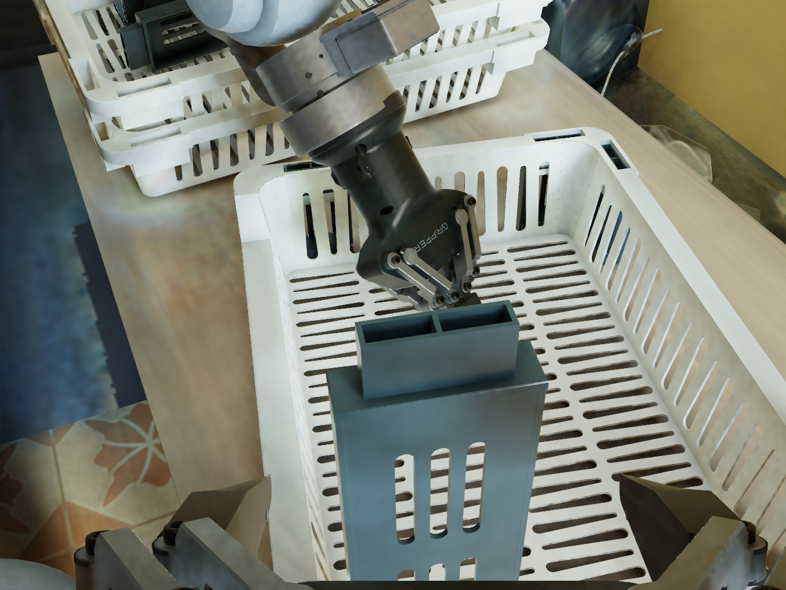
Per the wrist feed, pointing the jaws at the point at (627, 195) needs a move up.
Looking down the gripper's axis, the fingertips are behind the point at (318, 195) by 0.430m.
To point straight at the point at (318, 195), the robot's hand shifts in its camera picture up.
